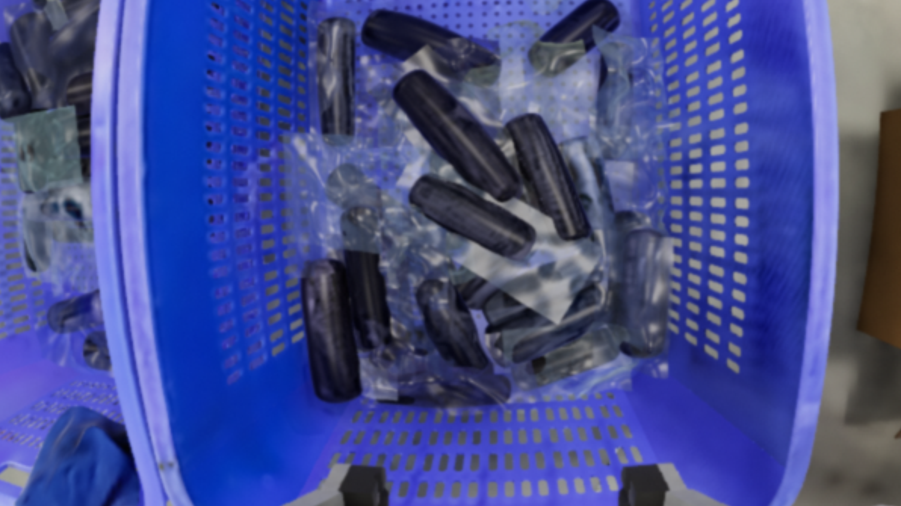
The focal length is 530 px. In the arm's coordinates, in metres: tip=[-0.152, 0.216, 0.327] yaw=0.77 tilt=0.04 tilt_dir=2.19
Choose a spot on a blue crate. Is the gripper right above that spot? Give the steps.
Blue crate: at (791, 219)
Spot straight below the gripper: (499, 283)
Gap right in the image ~ 0.177 m
Gap up in the image ~ 0.075 m
Image right, in the arm's axes = (cos(yaw), sin(yaw)) = (cos(0.77), sin(0.77)) = (0.718, 0.696)
Image up, in the arm's axes = (-sin(yaw), cos(yaw)) = (-0.696, 0.718)
Move = gap right * image right + gap up * image up = 0.177 * (0.718, 0.696) + 0.075 * (-0.696, 0.718) = (0.075, 0.177) m
New position = tip + move = (-0.152, 0.216) + (0.075, 0.177) = (-0.077, 0.393) m
Length of the move = sqrt(0.075**2 + 0.177**2) = 0.192 m
Lined up (within 0.02 m)? 0.192 >= 0.02, so no
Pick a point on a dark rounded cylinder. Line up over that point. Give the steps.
Dark rounded cylinder: at (437, 109)
Spot straight below the gripper: (499, 283)
Gap right in the image ~ -0.054 m
Gap up in the image ~ 0.164 m
Image right, in the arm's axes = (cos(yaw), sin(yaw)) = (cos(0.77), sin(0.77)) = (0.718, 0.696)
Image up, in the arm's axes = (-sin(yaw), cos(yaw)) = (-0.696, 0.718)
Move = gap right * image right + gap up * image up = -0.054 * (0.718, 0.696) + 0.164 * (-0.696, 0.718) = (-0.153, 0.080) m
New position = tip + move = (-0.152, 0.216) + (-0.153, 0.080) = (-0.305, 0.296) m
Length of the move = sqrt((-0.153)**2 + 0.080**2) = 0.173 m
Lined up before moving (within 0.02 m)? 0.173 >= 0.02, so no
